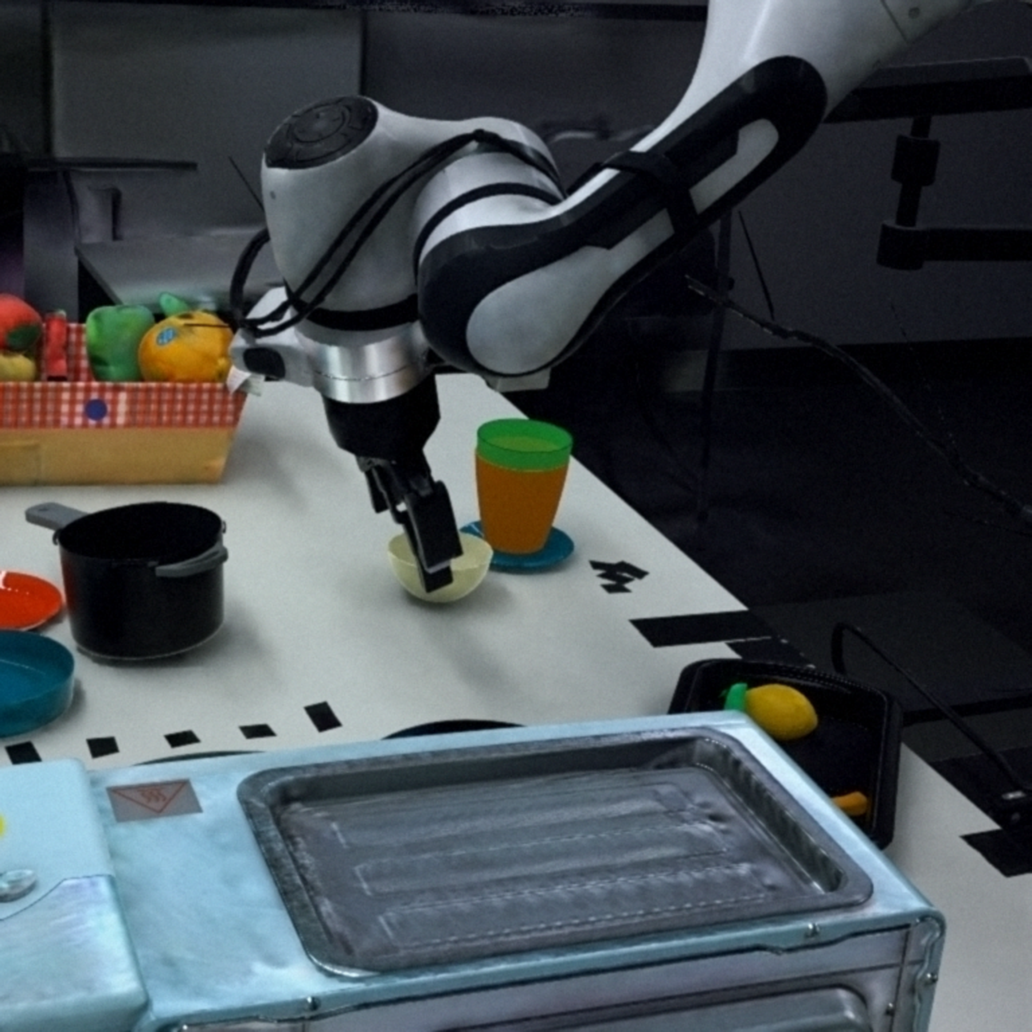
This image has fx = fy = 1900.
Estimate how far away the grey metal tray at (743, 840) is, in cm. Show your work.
True span ≈ 22.9 cm
Edges: (273, 878), (811, 816)
Span in pixels = √((811 - 273)² + (878 - 816)²) = 542 px
Distance from the camera = focal length · true span / span in pixels = 1900 · 22.9 / 542 = 80.3 cm
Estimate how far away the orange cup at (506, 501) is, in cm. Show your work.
True span ≈ 6.5 cm
Edges: (478, 498), (557, 508)
Span in pixels = √((557 - 478)² + (508 - 498)²) = 80 px
Distance from the camera = focal length · true span / span in pixels = 1900 · 6.5 / 80 = 154.4 cm
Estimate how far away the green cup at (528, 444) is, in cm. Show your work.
True span ≈ 7.9 cm
Edges: (477, 444), (572, 444)
Span in pixels = 572 - 477 = 95 px
Distance from the camera = focal length · true span / span in pixels = 1900 · 7.9 / 95 = 158.0 cm
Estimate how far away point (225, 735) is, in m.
1.246
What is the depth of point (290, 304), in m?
1.127
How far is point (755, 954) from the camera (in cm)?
72.6
